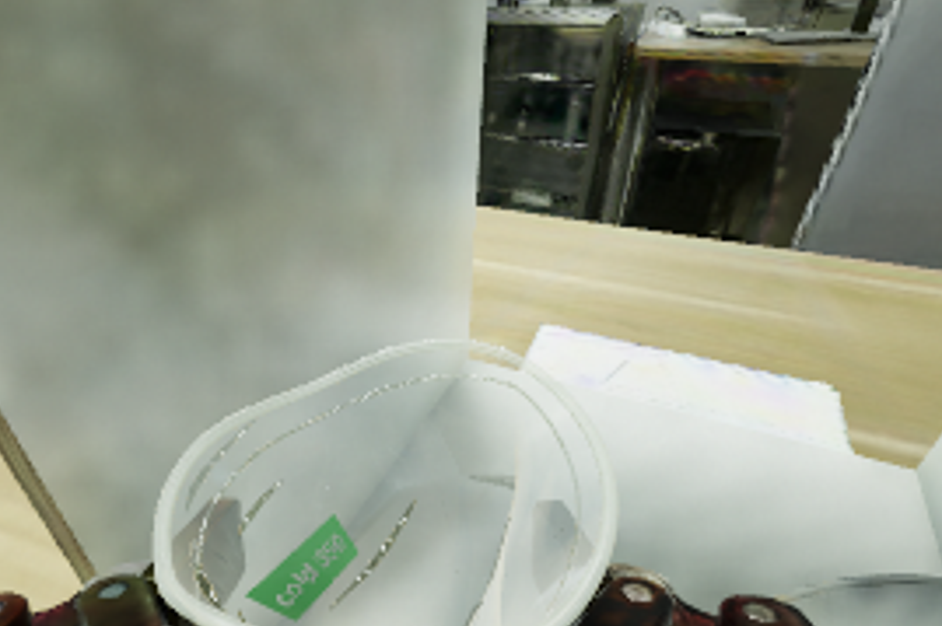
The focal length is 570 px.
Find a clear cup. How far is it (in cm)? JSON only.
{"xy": [222, 564], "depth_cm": 12.4}
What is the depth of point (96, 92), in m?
0.124
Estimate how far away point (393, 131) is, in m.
0.245
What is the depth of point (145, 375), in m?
0.157
